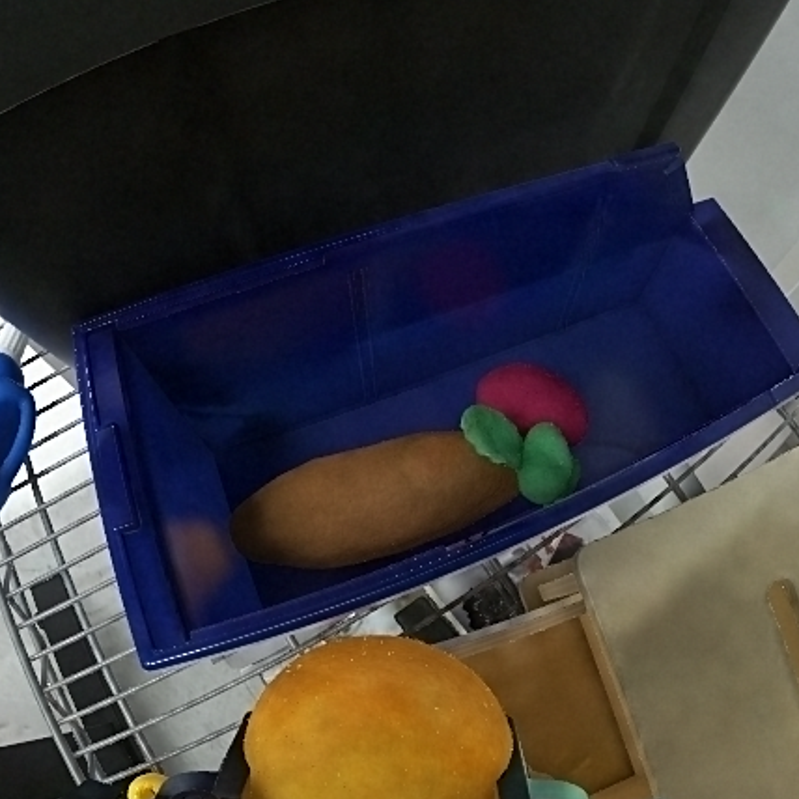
**Give me the depth of the crimson toy at (510,413). (Unit: centimetres) Leave out the unit.**
28.7

**how far do I still have to push forward to be even with the brown elongated toy at (420,493)
(Unit: centimetres) Leave out the unit.**
11.8

**I need to line up with the crimson toy at (510,413). How far sideways? (Unit: centimetres)**
5.5 right

**vertical gripper-frame offset to the crimson toy at (510,413)? (Unit: centimetres)**
7.5 up

**Operator question: is the brown elongated toy at (420,493) to the gripper's left in this view?**
no

**Figure out if the end effector must move up or down in its own image frame to point at the brown elongated toy at (420,493).**
up

